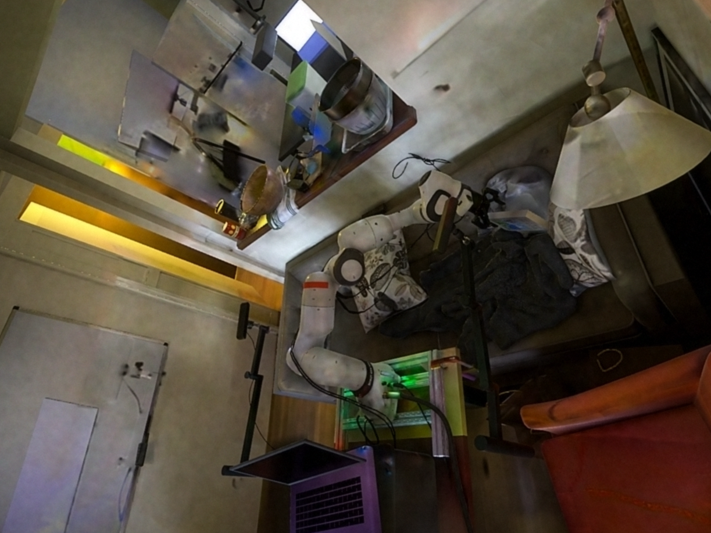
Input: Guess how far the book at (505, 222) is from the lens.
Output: Estimated at 1.51 metres.
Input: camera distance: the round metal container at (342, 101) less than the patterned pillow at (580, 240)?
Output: nope
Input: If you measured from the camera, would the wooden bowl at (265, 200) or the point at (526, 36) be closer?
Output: Going with the point at (526, 36).
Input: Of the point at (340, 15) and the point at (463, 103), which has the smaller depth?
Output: Should be the point at (340, 15).
